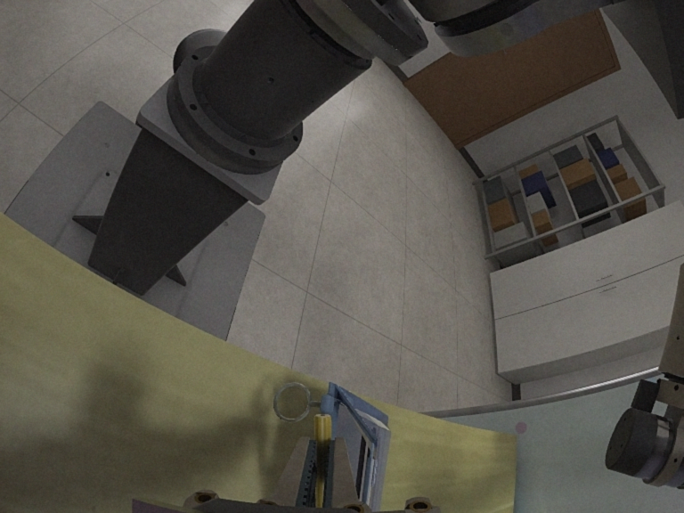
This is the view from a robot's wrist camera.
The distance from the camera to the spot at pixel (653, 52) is 12 cm.
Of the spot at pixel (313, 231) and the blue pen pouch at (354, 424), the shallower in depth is the blue pen pouch at (354, 424).
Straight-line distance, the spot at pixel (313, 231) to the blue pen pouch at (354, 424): 123 cm.
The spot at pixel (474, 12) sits 16 cm from the camera.
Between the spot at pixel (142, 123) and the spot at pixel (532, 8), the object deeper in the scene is the spot at pixel (142, 123).
